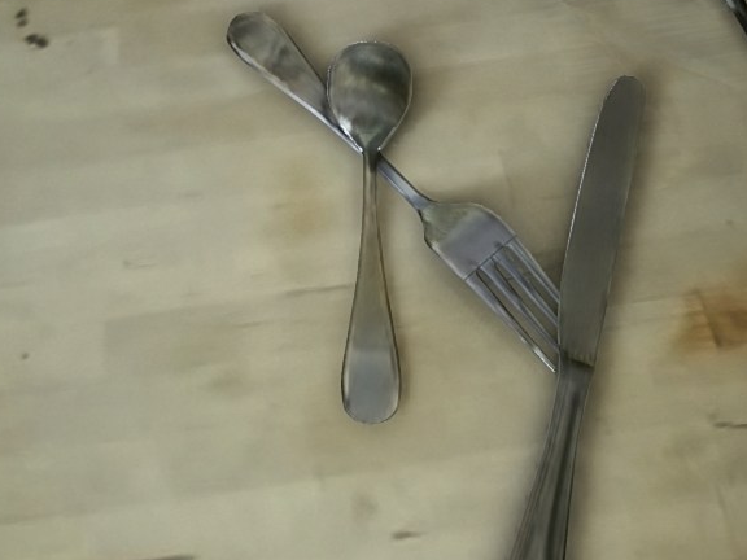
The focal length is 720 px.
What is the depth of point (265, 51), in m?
0.315
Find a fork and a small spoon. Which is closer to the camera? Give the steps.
Fork: pixel (461, 246), depth ≈ 26.6 cm
Small spoon: pixel (380, 70), depth ≈ 29.7 cm
Compare the depths: 26.6 < 29.7
Answer: fork
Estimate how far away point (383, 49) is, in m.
0.305
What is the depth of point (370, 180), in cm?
29.0
